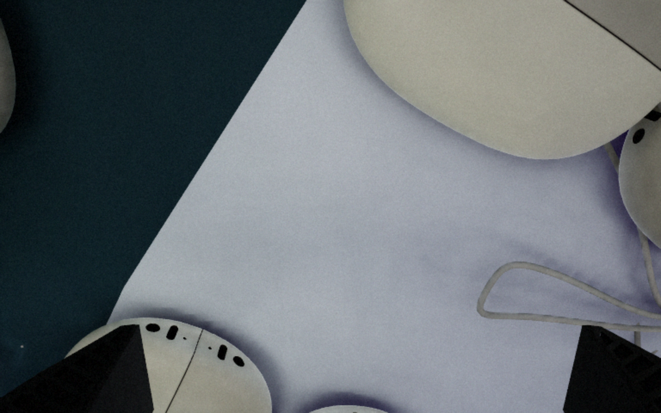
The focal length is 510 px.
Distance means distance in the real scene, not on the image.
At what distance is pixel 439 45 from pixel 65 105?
0.124 metres

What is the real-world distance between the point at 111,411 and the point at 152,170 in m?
0.092

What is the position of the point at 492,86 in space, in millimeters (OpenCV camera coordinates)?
(46, -34, 144)

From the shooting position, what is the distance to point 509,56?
0.139m

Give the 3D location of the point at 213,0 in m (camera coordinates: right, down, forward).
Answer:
(-0.037, -0.065, 0.159)

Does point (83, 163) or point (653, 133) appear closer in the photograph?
point (653, 133)

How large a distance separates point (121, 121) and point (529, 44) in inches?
5.17

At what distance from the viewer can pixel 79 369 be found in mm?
109

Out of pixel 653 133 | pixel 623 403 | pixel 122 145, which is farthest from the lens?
pixel 122 145

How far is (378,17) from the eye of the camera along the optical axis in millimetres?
140

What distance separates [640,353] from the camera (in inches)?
4.49

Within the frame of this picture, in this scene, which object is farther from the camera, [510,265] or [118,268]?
[118,268]

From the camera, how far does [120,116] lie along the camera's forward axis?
17.2 cm

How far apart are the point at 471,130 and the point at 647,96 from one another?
0.050m

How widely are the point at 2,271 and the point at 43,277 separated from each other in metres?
0.015

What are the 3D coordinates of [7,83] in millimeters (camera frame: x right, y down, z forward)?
(-97, -37, 151)

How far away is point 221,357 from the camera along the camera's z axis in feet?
0.652

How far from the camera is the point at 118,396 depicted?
0.368ft

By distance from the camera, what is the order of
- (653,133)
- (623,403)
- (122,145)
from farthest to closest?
(122,145) → (653,133) → (623,403)

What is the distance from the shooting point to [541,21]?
0.443 feet

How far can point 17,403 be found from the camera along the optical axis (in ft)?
0.335

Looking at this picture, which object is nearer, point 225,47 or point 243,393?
point 225,47

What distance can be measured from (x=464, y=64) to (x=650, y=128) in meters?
0.066
